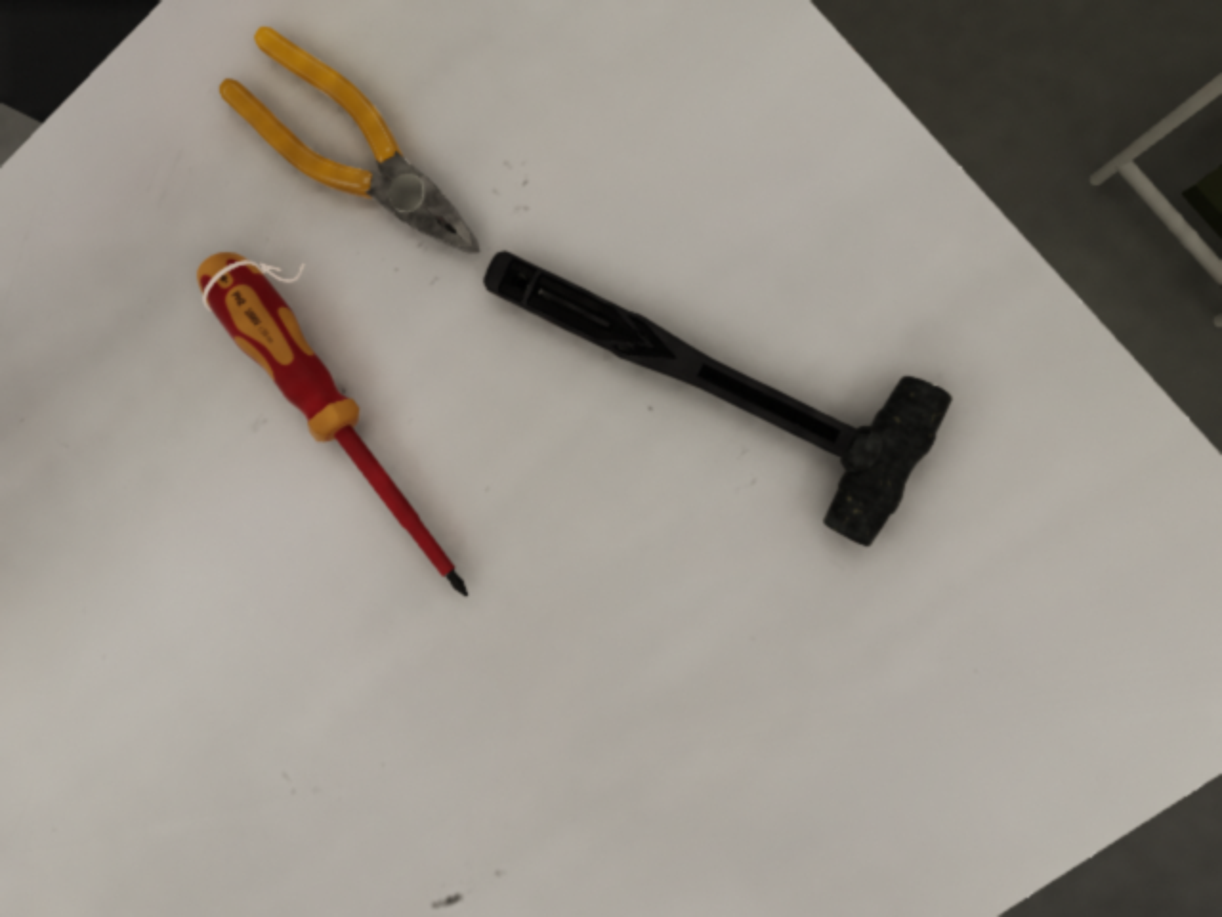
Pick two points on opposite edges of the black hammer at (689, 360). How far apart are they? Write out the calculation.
Actual size ≈ 20.4 cm
Edge pixels: (490, 261), (911, 471)
Size in the image = √((911 - 490)² + (471 - 261)²) = 470 px
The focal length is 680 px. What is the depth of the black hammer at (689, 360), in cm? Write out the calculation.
Depth = focal length × actual size / size in the image = 680 × 20.4 / 470 = 29.5 cm
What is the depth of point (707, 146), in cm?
31.3
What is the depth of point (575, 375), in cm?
32.3
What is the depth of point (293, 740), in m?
0.347
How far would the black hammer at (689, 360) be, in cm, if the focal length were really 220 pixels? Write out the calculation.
Depth = focal length × actual size / size in the image = 220 × 20.4 / 470 = 9.5 cm
